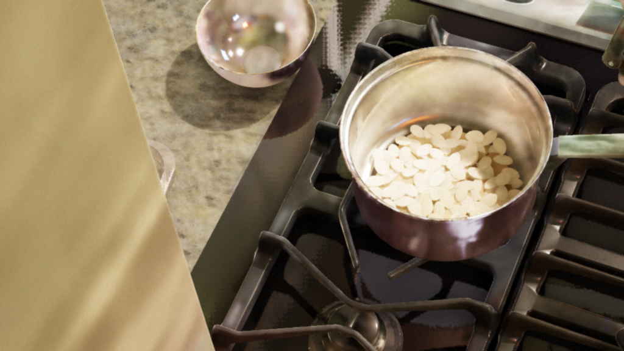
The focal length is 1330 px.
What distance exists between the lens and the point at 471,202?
1.191m

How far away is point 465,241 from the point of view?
112.8 centimetres

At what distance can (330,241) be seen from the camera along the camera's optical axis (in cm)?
125.3

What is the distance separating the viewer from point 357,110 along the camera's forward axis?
116.8cm

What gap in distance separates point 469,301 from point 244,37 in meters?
0.406

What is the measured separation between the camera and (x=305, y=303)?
3.999ft

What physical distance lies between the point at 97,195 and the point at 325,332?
0.634 m

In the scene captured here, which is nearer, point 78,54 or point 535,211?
point 78,54

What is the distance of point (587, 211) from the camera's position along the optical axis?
1197 mm

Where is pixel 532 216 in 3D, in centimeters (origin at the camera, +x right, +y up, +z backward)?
(20.2, -3.8, -122.0)

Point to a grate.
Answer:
(582, 258)

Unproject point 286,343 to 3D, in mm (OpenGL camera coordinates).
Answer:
(-23, -152, -1198)

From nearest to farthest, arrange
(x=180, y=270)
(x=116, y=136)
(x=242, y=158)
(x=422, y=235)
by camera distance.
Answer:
(x=116, y=136), (x=180, y=270), (x=422, y=235), (x=242, y=158)

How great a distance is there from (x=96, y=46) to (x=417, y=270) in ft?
2.521

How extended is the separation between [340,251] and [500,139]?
181mm

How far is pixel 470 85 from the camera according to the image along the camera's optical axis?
1209 millimetres

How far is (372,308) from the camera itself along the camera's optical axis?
115.0 centimetres

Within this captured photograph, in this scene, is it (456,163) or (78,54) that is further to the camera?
(456,163)
